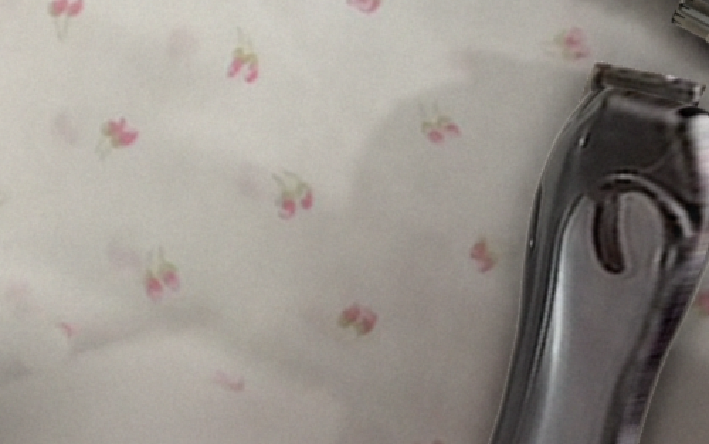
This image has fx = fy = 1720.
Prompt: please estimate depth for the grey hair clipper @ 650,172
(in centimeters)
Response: 39.8 centimeters.

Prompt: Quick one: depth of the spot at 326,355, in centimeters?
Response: 43.9 centimeters.

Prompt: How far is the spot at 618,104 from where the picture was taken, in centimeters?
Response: 40.9 centimeters.

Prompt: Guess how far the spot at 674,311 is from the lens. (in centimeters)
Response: 39.9 centimeters.

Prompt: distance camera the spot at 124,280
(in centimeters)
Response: 44.9 centimeters.

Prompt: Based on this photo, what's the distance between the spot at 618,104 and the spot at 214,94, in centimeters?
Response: 10.7 centimeters.

